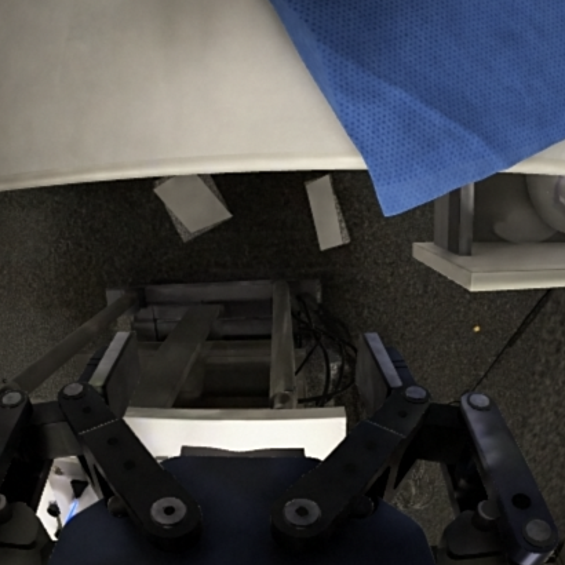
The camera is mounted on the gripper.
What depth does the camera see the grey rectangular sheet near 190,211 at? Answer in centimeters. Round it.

118 centimetres

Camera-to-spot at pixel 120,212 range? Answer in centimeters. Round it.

118 centimetres

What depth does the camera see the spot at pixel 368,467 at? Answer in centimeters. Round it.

9 centimetres

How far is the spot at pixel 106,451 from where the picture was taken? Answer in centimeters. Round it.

9 centimetres

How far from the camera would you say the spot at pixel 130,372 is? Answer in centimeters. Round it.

15 centimetres

